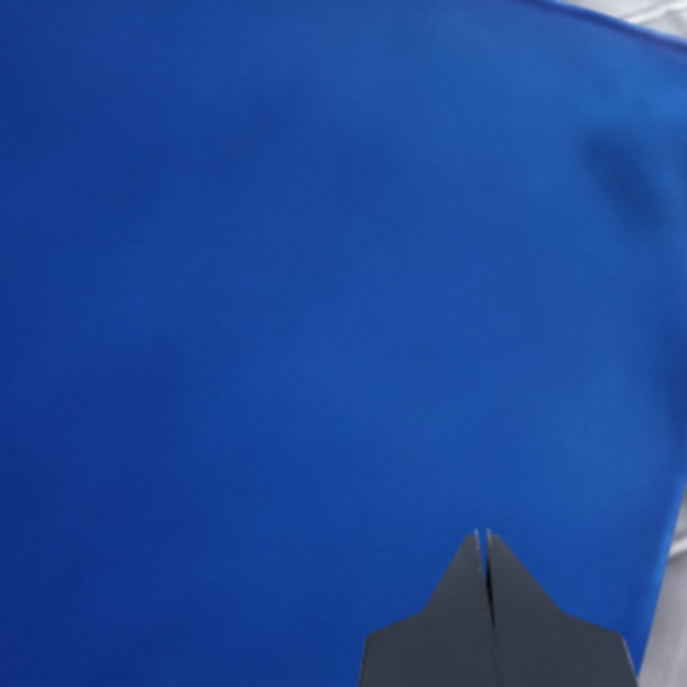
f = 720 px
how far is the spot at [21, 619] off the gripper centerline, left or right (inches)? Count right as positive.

-3.7

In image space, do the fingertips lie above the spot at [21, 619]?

yes

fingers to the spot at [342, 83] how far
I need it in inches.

5.8

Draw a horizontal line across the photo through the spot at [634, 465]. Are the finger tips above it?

no

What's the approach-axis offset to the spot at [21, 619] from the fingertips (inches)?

1.4

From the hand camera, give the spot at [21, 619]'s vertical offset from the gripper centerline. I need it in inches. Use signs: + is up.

-1.5

